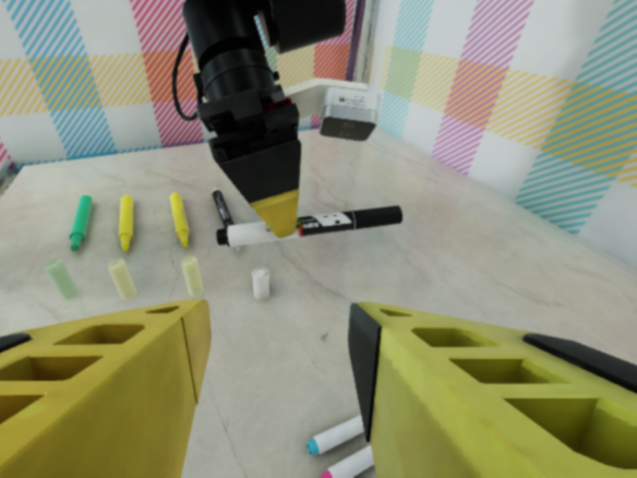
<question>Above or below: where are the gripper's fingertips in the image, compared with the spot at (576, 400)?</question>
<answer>In the image, the gripper's fingertips are above the spot at (576, 400).</answer>
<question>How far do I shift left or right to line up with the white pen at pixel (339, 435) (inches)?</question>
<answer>It comes to 1.4 inches to the right.</answer>
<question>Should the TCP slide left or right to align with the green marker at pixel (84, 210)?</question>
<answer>Left!</answer>
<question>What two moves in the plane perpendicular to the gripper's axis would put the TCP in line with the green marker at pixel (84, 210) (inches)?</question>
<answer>Go 10.5 inches to the left and 3.1 inches down.</answer>
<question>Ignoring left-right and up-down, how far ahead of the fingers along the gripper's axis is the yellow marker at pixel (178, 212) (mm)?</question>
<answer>About 325 millimetres.</answer>
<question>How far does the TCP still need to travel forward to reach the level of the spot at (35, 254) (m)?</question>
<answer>About 0.265 metres along the axis.</answer>
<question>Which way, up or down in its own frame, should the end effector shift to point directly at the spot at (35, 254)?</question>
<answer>For pointing at the spot at (35, 254), the required vertical shift in the gripper frame is down.</answer>
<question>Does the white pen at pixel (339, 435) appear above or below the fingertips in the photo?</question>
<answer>The white pen at pixel (339, 435) appears below the fingertips in the photo.</answer>
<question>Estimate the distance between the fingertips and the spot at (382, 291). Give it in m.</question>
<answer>About 0.266 metres.</answer>
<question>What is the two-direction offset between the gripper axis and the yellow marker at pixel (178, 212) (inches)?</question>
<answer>The in-plane displacement from the gripper axis to the yellow marker at pixel (178, 212) amounts to 5.6 inches to the left and 3.1 inches down.</answer>
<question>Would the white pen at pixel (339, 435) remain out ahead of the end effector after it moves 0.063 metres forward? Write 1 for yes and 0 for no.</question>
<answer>1</answer>
